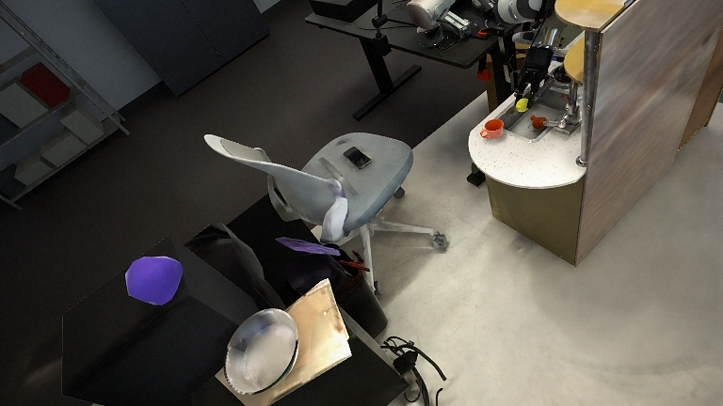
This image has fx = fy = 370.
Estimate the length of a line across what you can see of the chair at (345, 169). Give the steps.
True span ≈ 51.6 cm
Edge pixels: (297, 218), (380, 136)
Apparent span = √((380 − 297)² + (218 − 136)²) = 117 px
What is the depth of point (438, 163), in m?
2.024
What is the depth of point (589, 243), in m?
1.390
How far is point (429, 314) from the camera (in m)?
1.526
